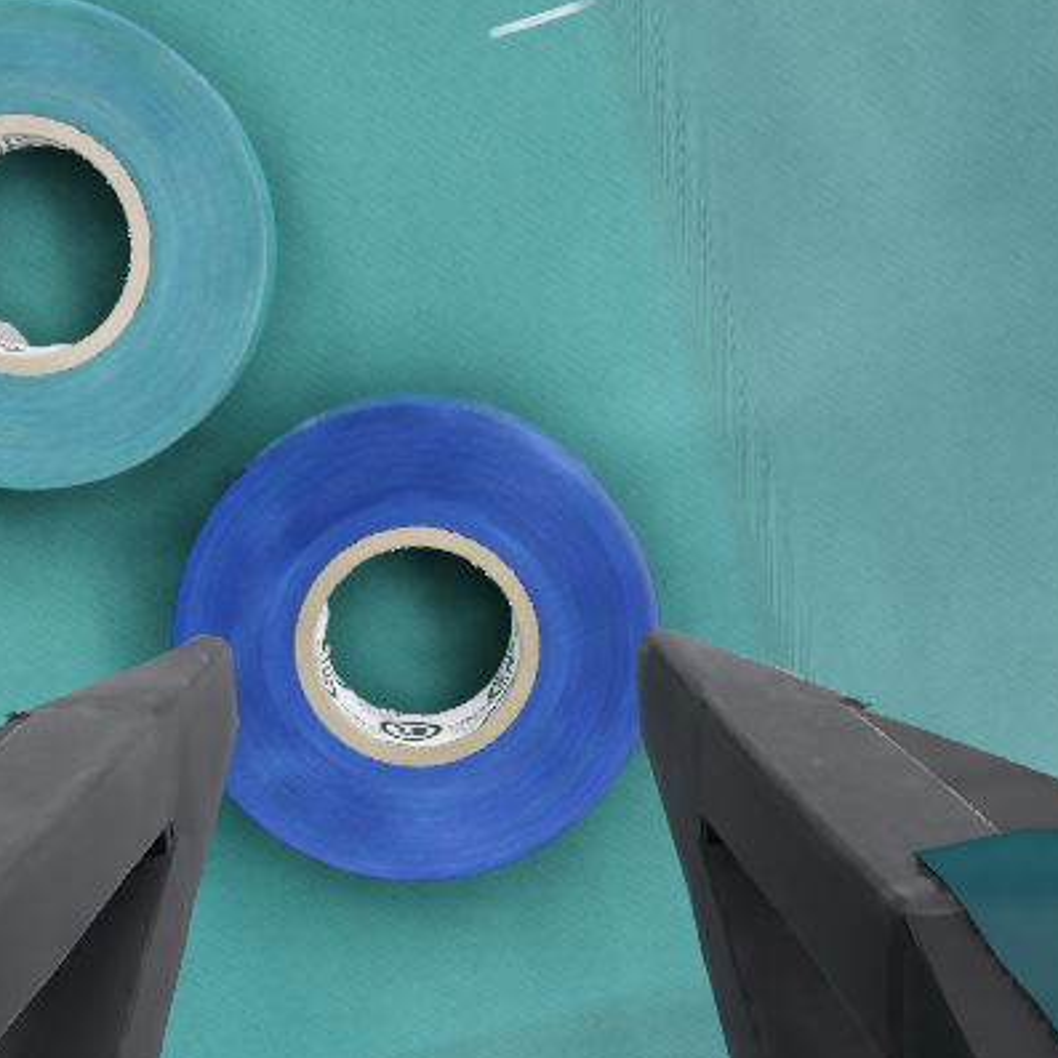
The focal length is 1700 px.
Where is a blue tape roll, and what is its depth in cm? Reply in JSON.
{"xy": [536, 491], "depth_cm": 25.8}
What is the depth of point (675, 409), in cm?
27.6
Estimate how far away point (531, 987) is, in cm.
29.3
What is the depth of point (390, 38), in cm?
26.5
